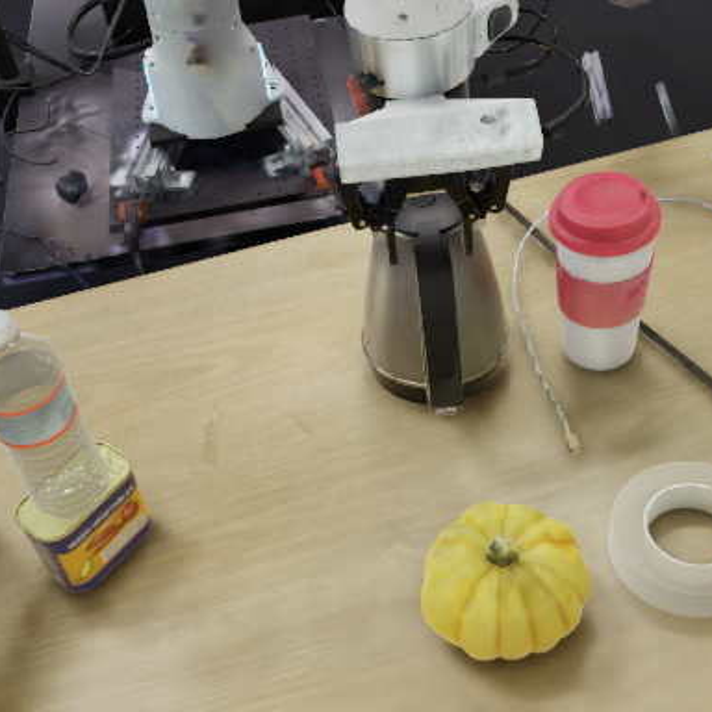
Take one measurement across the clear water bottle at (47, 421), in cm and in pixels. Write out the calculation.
Physical span ≈ 6.2 cm
Edge pixels: (1, 443), (81, 407)
Span in pixels = sqrt((81 - 1)^2 + (443 - 407)^2) = 88 px
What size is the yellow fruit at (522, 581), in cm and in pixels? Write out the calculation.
Physical span ≈ 12.6 cm
Edge pixels: (424, 581), (591, 581)
Span in pixels = 591 - 424 = 167 px
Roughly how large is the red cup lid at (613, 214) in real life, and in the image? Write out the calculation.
Physical span ≈ 9.4 cm
Edge pixels: (549, 214), (661, 214)
Span in pixels = 661 - 549 = 112 px
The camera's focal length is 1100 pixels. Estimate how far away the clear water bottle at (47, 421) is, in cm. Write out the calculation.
Depth = focal length * physical span / span in pixels = 1100 * 6.2 / 88 = 77.5 cm
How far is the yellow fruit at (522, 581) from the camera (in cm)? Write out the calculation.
Depth = focal length * physical span / span in pixels = 1100 * 12.6 / 167 = 83.0 cm
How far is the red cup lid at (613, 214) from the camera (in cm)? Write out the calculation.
Depth = focal length * physical span / span in pixels = 1100 * 9.4 / 112 = 92.3 cm
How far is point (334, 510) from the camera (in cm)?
95.4
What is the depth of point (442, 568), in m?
0.829
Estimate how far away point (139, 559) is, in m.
0.939
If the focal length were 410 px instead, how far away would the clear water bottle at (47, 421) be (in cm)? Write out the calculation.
Depth = focal length * physical span / span in pixels = 410 * 6.2 / 88 = 28.9 cm
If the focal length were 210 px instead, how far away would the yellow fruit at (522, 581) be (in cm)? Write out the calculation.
Depth = focal length * physical span / span in pixels = 210 * 12.6 / 167 = 15.8 cm
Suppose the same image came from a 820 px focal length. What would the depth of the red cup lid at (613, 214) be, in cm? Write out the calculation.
Depth = focal length * physical span / span in pixels = 820 * 9.4 / 112 = 68.8 cm
